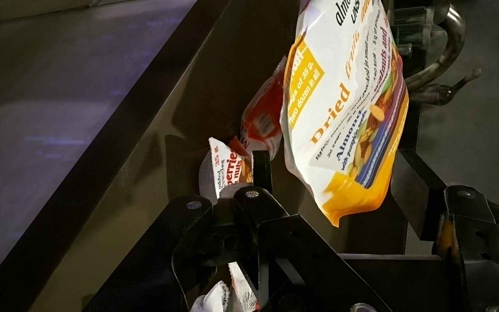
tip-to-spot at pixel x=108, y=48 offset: 0.170 m left, then 0.025 m up, then 0.202 m forward
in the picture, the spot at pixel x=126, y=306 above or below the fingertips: below
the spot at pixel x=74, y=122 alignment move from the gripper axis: 0.169 m left, then 0.017 m down
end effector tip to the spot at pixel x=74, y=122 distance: 0.203 m
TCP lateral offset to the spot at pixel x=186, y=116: 0.082 m left
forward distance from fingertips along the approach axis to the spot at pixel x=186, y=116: 0.098 m
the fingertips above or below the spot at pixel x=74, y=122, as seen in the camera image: below
